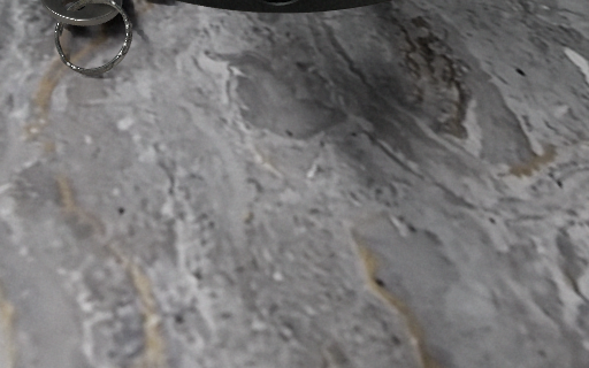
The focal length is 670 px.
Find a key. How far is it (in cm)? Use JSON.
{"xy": [83, 17], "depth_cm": 15.5}
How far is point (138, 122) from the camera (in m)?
0.148
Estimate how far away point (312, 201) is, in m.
0.138
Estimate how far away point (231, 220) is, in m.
0.134
